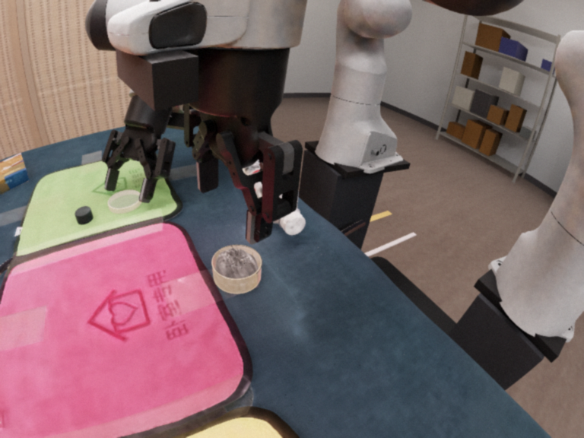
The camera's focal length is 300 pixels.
Report the depth value at the spot at pixel [139, 357]. Measure in inches. Leave out the unit.
9.4
depth check: the spot at pixel [31, 93] beyond the spot at pixel [191, 264]? Reply YES or NO.
YES
The spot at pixel [191, 264] from the translucent round container near [242, 260], distance (inches)? Leave out the unit.
2.8
